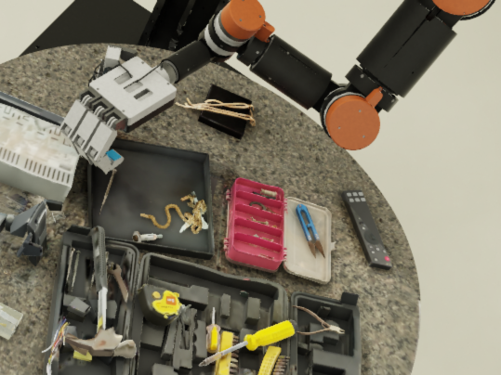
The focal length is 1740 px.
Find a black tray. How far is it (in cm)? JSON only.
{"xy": [140, 177], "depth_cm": 312.4}
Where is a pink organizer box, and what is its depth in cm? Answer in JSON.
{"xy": [286, 248], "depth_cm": 311.6}
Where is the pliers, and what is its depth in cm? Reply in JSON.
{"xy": [336, 329], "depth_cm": 303.4}
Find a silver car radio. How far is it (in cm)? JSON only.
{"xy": [9, 140], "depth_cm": 300.7}
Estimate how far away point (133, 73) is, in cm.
293.6
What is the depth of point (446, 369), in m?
4.074
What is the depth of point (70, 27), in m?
3.796
